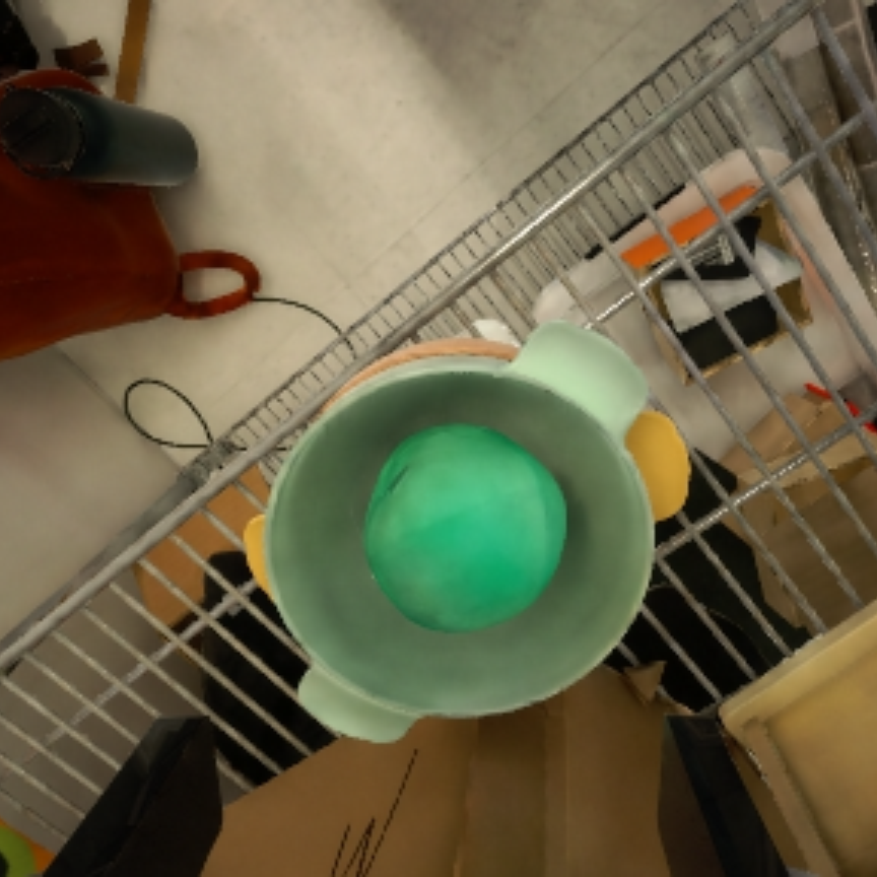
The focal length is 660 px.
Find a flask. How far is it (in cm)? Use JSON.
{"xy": [89, 138], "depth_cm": 66.9}
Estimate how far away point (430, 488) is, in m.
0.19
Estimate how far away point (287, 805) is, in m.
0.30
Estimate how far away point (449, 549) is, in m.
0.19
